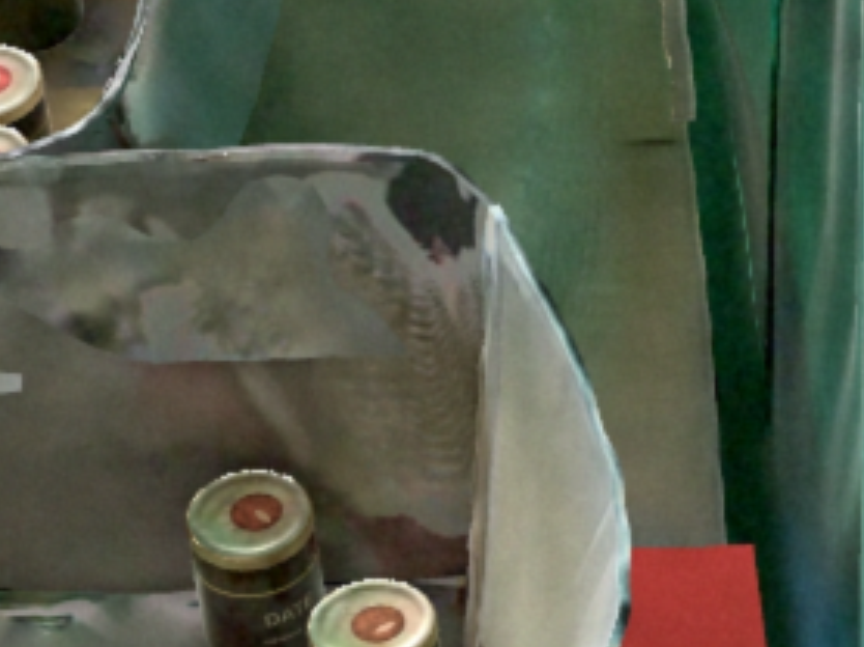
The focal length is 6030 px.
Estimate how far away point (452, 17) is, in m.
2.714
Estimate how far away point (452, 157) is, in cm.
264.4
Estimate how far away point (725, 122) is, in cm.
271.4
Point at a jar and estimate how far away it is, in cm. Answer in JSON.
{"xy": [243, 614], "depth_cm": 228.2}
